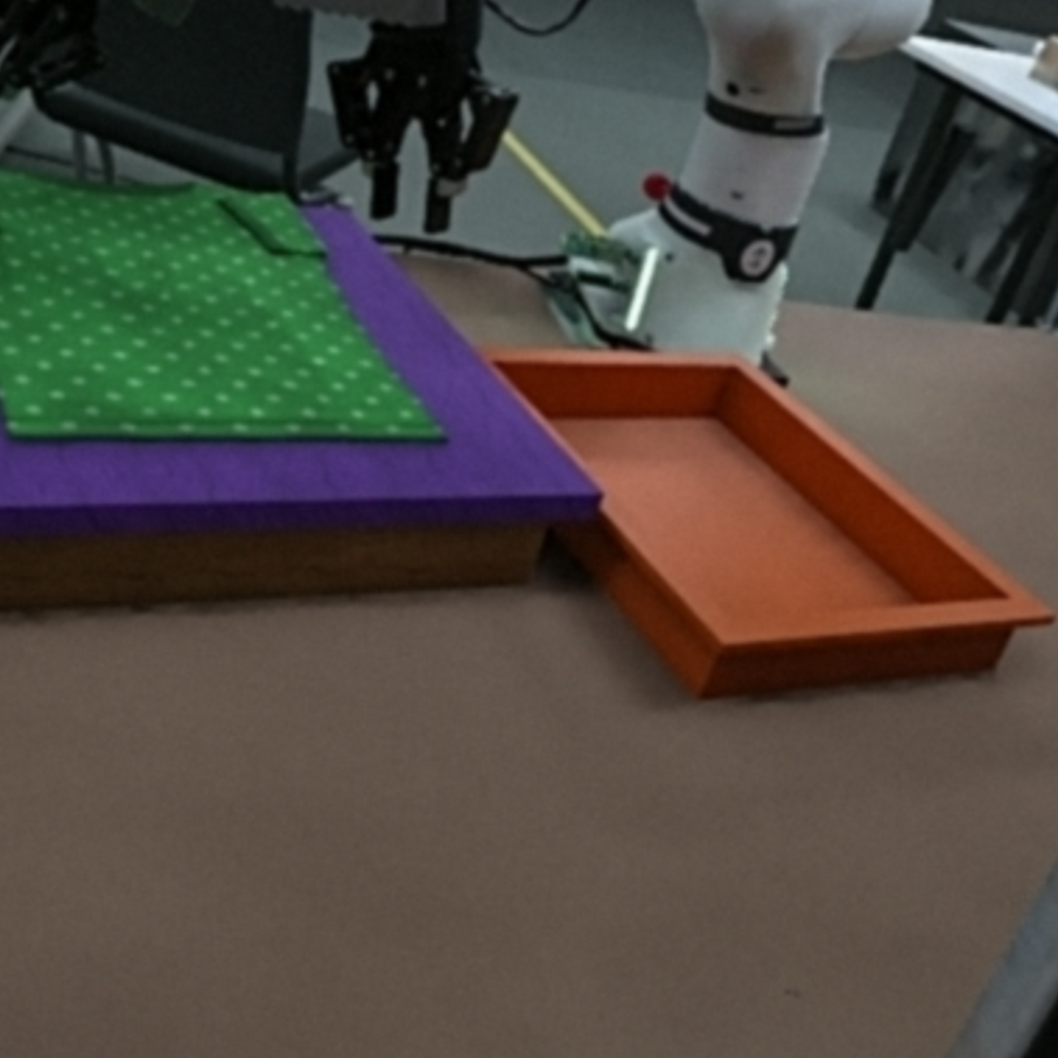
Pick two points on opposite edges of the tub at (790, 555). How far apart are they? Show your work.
True span ~ 38.8 cm
Edges: (507, 350), (904, 679)
Span in the image = sqrt((904 - 507)**2 + (679 - 350)**2) = 516 px
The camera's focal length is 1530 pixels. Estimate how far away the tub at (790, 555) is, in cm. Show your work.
Depth = focal length * true span / span in the image = 1530 * 38.8 / 516 = 115.0 cm
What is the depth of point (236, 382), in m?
1.009
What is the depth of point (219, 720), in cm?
84.8
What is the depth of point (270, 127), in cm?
233.3
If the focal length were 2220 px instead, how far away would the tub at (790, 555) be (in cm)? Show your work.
Depth = focal length * true span / span in the image = 2220 * 38.8 / 516 = 166.9 cm
